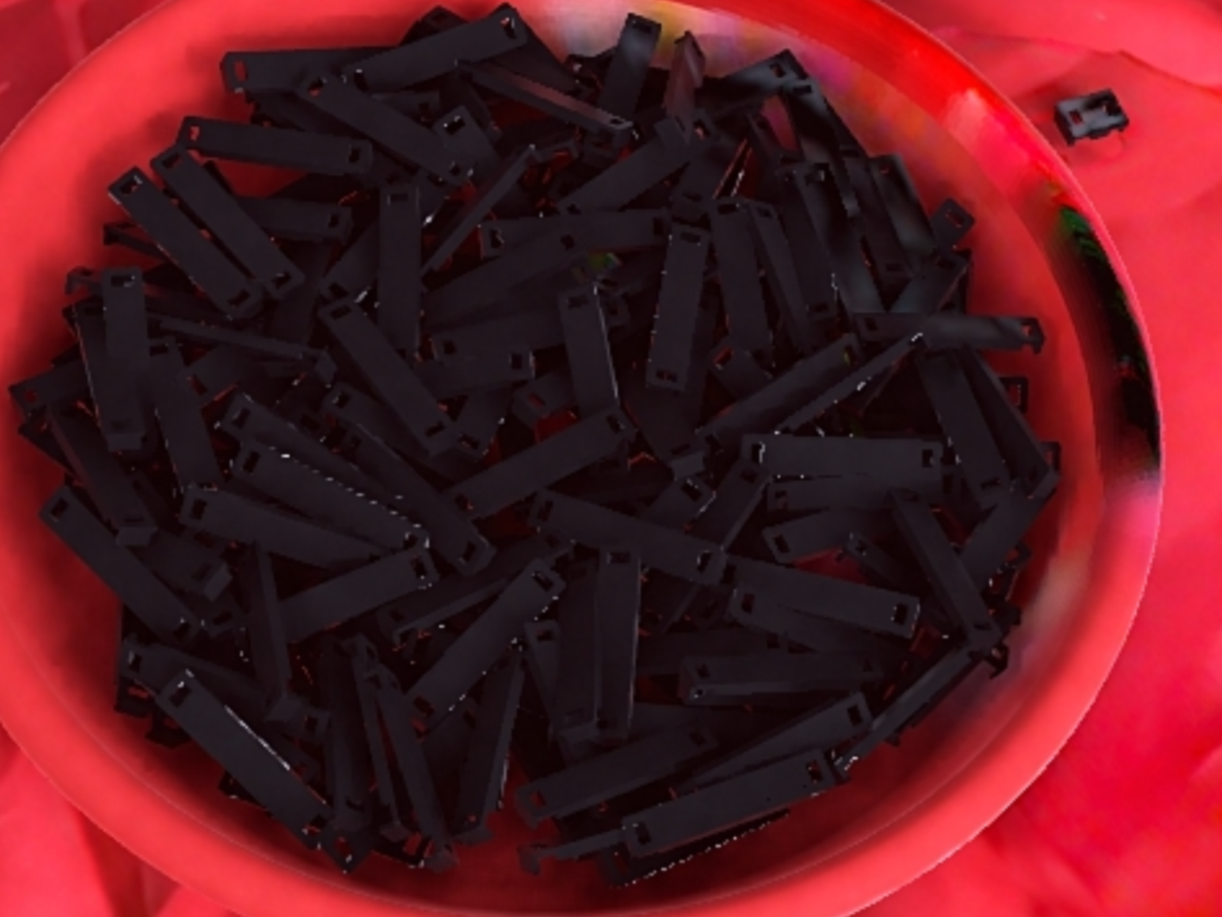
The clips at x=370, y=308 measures 21 cm across.
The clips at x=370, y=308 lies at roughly 52 cm from the camera.
